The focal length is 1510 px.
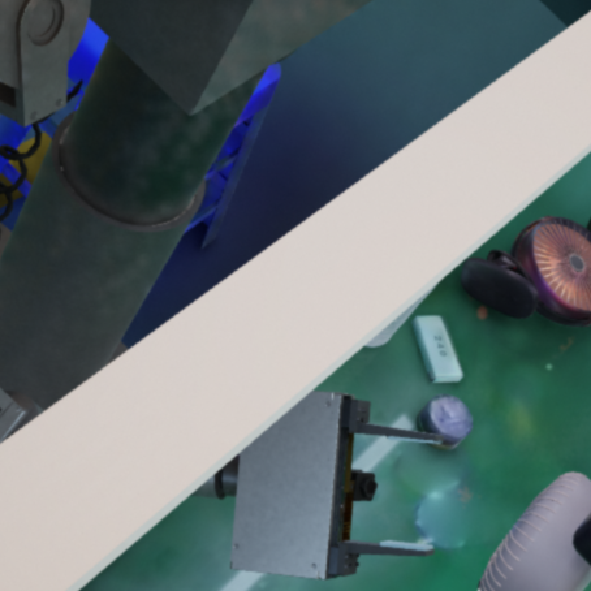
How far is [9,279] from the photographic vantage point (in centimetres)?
157.8

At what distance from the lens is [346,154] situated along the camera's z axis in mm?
3106

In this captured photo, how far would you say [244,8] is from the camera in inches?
43.14

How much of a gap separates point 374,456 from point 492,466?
16.4cm

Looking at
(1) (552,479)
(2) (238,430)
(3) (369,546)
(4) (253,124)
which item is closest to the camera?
(2) (238,430)

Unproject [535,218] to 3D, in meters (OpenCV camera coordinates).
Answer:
(0.339, -0.109, 2.125)

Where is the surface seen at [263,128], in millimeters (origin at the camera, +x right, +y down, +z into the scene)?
(-64, -336, 3051)

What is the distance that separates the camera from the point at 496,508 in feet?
5.951

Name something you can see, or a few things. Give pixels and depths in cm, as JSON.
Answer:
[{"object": "light blue block", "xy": [444, 361], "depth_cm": 188.8}]

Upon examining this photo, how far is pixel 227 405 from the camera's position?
63.6 cm

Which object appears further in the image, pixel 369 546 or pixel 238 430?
pixel 369 546

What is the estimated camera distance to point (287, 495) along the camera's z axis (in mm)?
1223

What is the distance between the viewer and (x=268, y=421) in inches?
25.70

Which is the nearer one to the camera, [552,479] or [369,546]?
[369,546]

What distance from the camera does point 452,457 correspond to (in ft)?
6.002

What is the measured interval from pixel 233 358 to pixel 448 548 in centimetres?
115.3

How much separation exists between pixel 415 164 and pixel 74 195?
2.381 feet

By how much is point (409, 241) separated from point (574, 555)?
54.7cm
